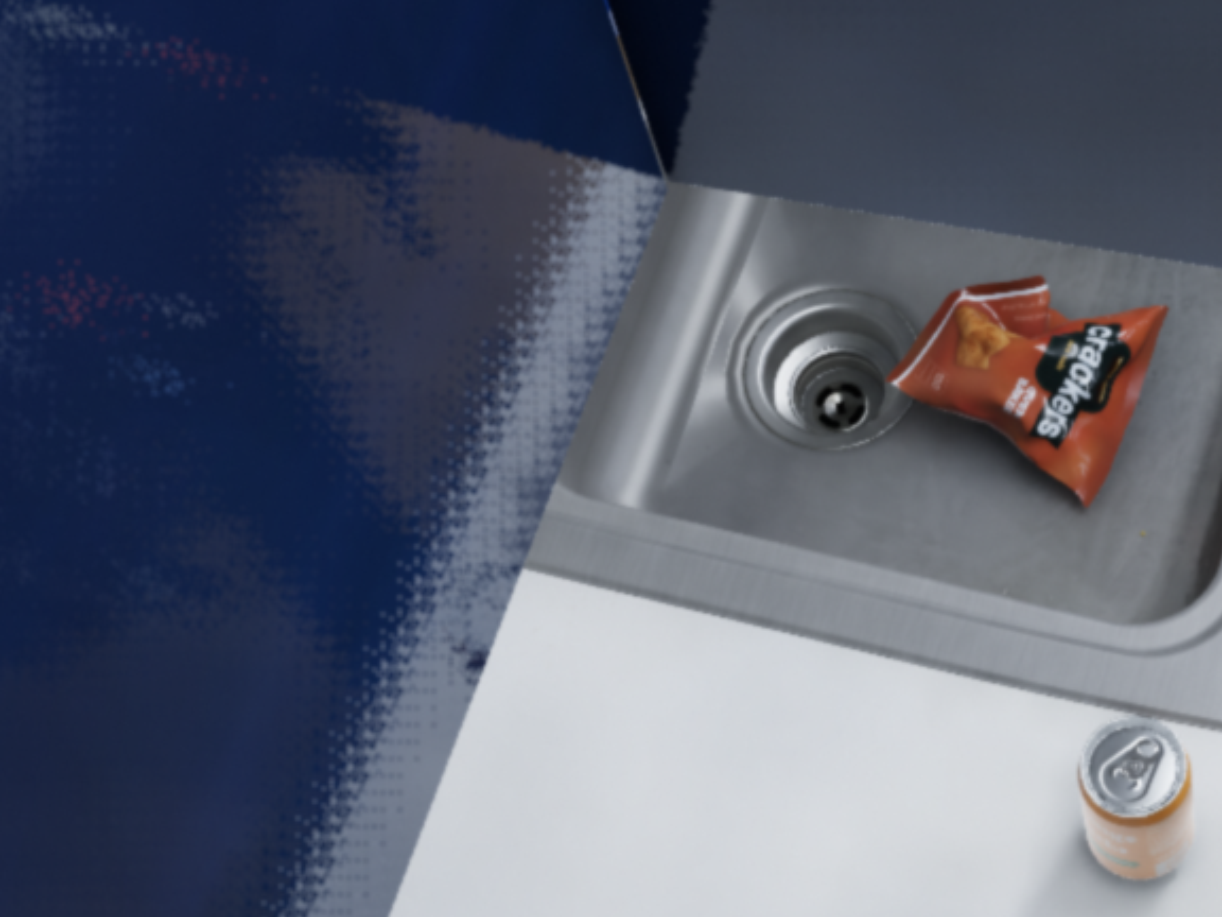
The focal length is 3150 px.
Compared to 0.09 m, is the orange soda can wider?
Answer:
no
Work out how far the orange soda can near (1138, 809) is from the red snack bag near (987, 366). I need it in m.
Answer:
0.40
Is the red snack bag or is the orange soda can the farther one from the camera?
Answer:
red snack bag
